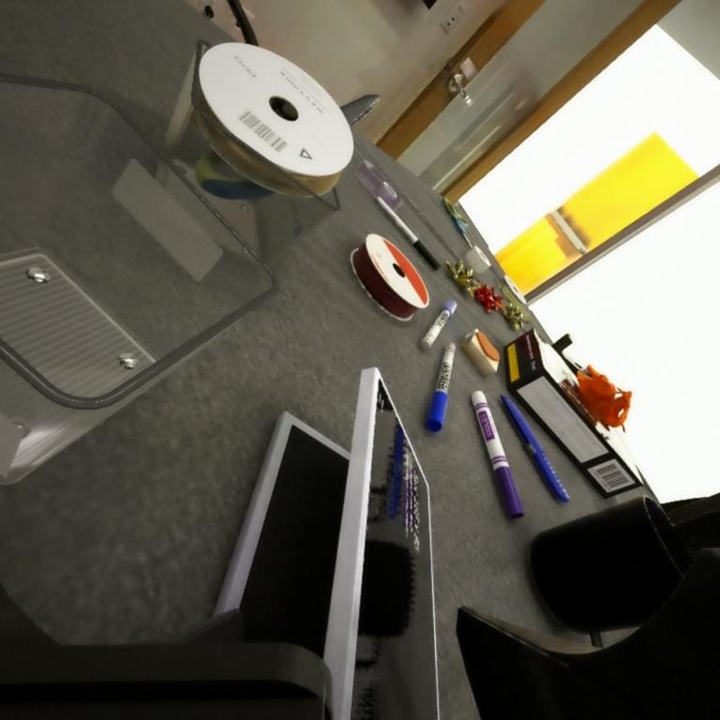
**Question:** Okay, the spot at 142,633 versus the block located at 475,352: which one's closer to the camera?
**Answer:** The spot at 142,633 is closer to the camera.

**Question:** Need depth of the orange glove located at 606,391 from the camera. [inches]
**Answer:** 21.6 inches from the camera.

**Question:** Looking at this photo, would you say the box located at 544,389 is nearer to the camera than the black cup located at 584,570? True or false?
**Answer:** false

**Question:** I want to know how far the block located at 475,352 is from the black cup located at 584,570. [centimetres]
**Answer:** About 27.0 centimetres, straight-line.

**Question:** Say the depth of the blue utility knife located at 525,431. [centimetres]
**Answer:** Around 49.5 centimetres.

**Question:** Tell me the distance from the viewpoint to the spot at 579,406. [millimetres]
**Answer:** It's 561 millimetres away.

